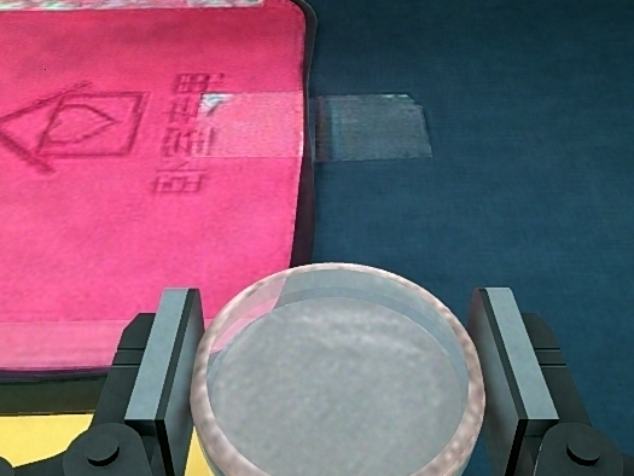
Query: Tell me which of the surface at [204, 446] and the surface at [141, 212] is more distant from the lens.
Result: The surface at [141, 212].
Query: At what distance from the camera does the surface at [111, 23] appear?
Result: 401 mm.
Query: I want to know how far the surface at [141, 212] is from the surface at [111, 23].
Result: 176 mm.
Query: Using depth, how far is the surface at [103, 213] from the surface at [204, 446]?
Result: 170 mm.
